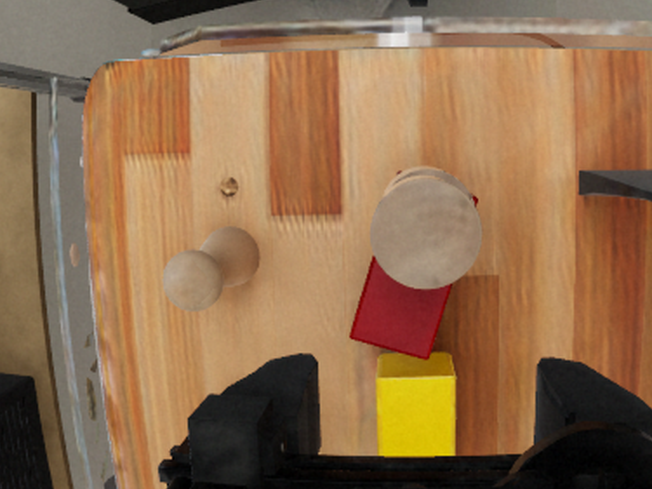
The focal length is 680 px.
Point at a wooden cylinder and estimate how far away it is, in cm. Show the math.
Position in the image: (430, 216)
Edge pixels: (425, 176), (425, 288)
Apparent size = 288 - 176 = 112 px
Physical size ≈ 2.9 cm
Depth = focal length * physical size / apparent size = 680 * 2.9 / 112 = 17.6 cm
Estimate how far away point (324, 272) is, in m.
0.261
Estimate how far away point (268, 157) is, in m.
0.260
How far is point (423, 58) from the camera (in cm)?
25.9
